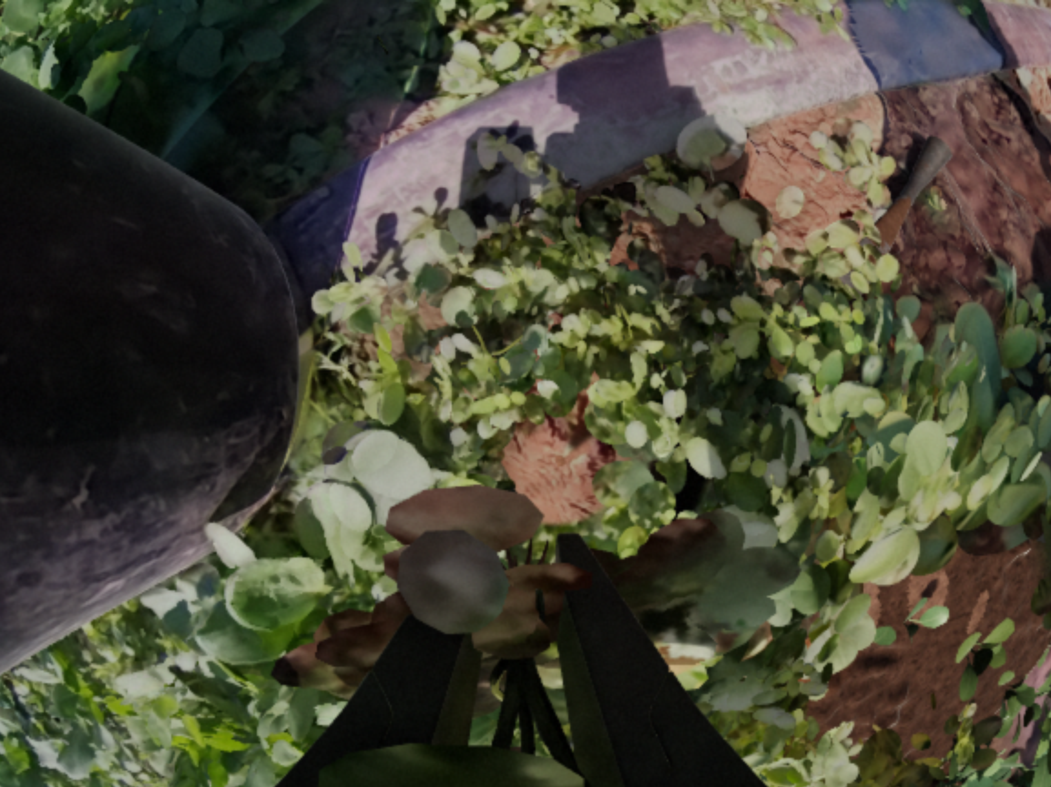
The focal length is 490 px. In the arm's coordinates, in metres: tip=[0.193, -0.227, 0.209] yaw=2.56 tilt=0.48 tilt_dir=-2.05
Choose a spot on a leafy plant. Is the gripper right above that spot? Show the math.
Leafy plant: pixel (922, 447)
Going straight down, the gripper lands at: (534, 425)
Gap right in the image ≈ 0.189 m
Gap up in the image ≈ 0.005 m (measured in the arm's xy plane; from this camera angle, the point appears below the landing spot)
Image right, in the arm's axes = (cos(yaw), sin(yaw)) = (cos(2.56), sin(2.56)) = (-0.836, 0.549)
Image up, in the arm's axes = (-sin(yaw), cos(yaw)) = (-0.549, -0.836)
Move = gap right * image right + gap up * image up = 0.189 * (-0.836, 0.549) + 0.005 * (-0.549, -0.836) = (-0.161, 0.100) m
New position = tip + move = (0.193, -0.227) + (-0.161, 0.100) = (0.032, -0.127) m
Distance to move = sqrt((-0.161)^2 + 0.100^2) = 0.190 m
Lined up (within 0.02 m)? 0.190 >= 0.02, so no
